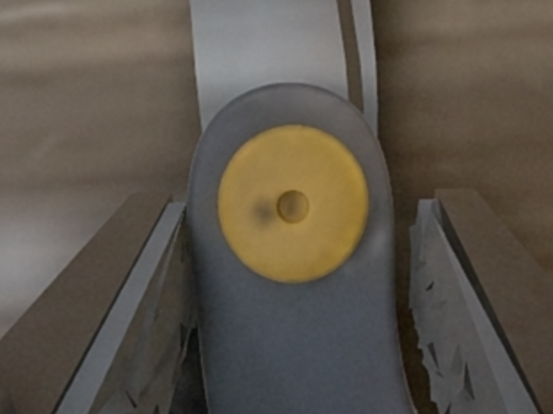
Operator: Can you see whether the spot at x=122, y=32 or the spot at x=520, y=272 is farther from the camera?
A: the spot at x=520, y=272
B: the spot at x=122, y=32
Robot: B
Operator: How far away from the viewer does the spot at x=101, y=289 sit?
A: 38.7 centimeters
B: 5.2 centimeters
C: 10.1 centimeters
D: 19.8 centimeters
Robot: B
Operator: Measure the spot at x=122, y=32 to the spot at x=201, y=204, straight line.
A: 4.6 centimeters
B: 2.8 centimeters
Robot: B
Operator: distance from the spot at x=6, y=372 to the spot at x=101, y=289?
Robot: 1.1 centimeters
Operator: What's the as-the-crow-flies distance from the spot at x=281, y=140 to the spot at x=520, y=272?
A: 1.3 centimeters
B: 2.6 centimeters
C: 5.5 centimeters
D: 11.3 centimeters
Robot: B
